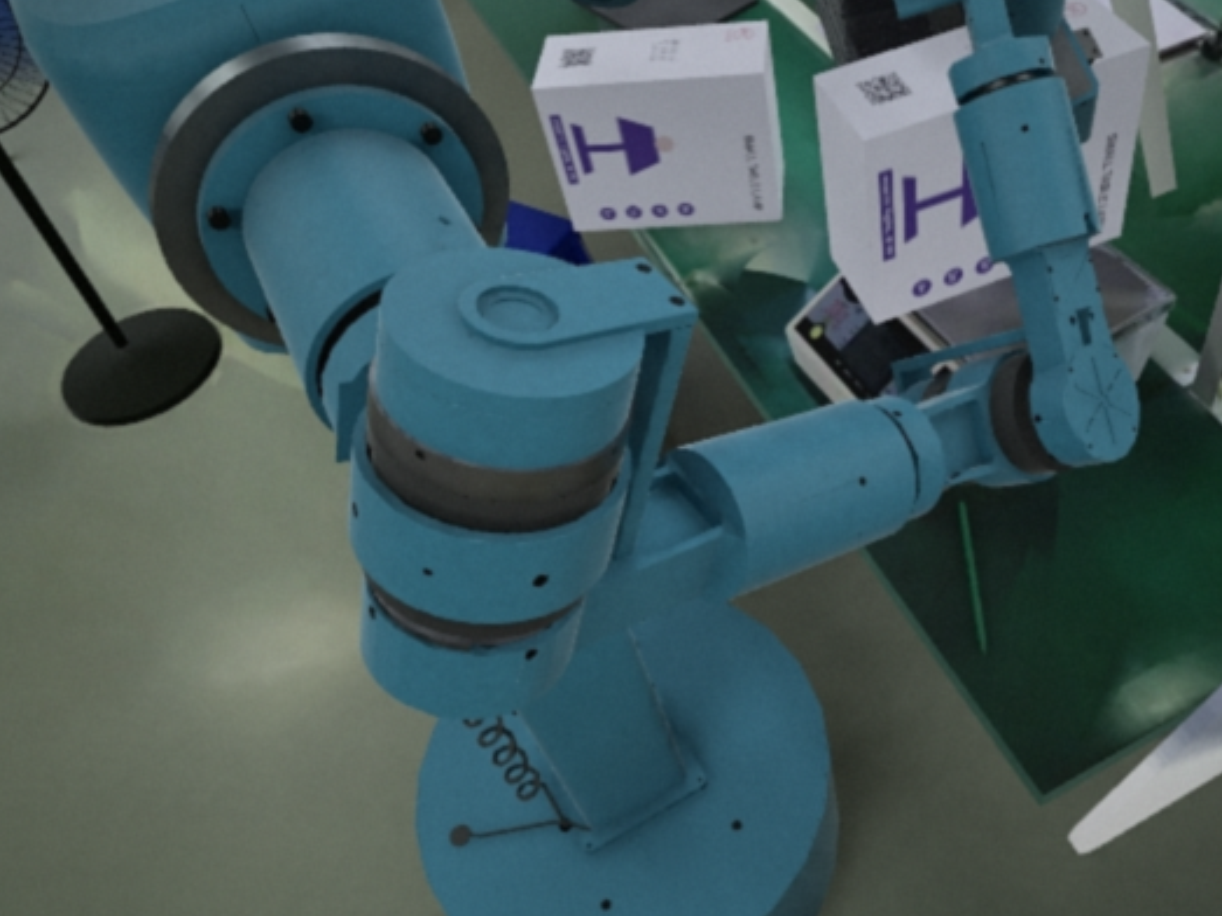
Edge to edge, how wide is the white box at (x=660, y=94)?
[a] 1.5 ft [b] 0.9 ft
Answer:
b
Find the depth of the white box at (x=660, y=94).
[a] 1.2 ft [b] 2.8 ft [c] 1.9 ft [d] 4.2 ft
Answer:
d
